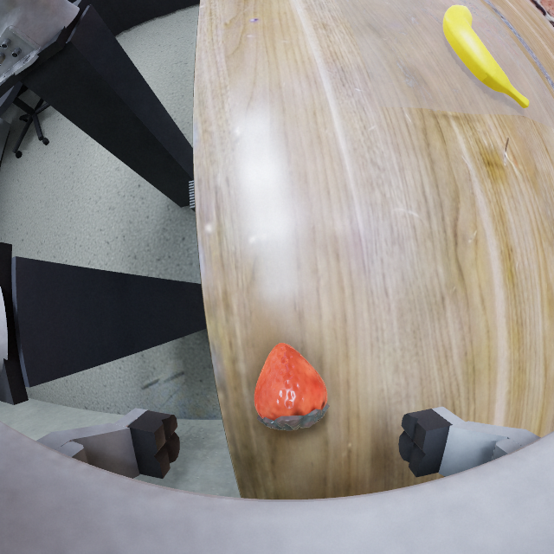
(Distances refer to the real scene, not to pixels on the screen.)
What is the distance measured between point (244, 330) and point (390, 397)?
0.362ft

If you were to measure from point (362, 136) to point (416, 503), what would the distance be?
0.682 ft

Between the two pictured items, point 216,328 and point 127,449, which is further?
point 216,328

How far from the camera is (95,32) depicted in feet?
0.913

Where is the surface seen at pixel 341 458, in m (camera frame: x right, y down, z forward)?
(0.046, 0.130, 0.162)

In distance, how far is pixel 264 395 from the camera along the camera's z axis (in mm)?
134

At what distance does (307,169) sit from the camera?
6.98 inches

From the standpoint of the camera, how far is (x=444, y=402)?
6.26 inches

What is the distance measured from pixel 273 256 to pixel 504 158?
0.226 meters

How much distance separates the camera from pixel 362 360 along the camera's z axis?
0.166 m

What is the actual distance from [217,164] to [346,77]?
133 mm

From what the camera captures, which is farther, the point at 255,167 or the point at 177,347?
the point at 177,347

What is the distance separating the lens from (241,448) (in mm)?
167

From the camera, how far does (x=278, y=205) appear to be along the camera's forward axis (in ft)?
0.580

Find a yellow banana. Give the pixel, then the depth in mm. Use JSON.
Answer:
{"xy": [456, 38], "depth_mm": 152}

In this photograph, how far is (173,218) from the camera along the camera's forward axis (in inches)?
43.04

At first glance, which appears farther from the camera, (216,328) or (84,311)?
(84,311)

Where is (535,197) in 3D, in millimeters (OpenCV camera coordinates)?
(238, -73, 163)
